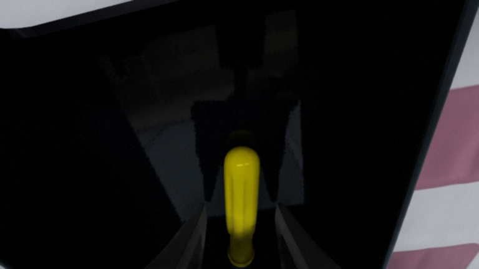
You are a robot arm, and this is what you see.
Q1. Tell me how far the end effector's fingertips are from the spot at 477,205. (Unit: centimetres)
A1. I'd put it at 15.7 centimetres.

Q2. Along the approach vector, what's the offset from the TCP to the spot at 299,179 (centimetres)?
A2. 0.6 centimetres from the fingertips.

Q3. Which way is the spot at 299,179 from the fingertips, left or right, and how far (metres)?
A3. 0.033 metres right or so.

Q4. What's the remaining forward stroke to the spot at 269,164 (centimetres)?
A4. 0.6 centimetres more.

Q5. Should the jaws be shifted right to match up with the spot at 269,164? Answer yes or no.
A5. yes

